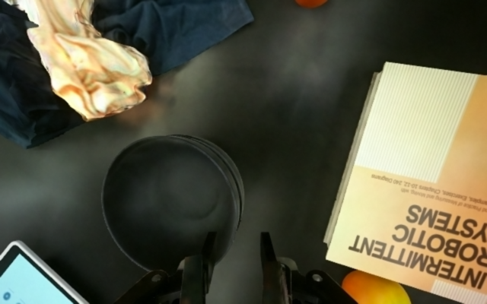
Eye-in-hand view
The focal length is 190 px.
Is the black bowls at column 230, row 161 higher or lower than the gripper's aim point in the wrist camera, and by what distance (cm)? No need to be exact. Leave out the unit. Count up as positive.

5

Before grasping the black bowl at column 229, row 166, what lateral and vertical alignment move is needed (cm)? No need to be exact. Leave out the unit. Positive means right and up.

(-1, 5)

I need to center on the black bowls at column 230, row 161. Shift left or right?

left

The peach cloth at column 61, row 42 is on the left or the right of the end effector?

left

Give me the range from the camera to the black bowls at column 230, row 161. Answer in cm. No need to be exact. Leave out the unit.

24

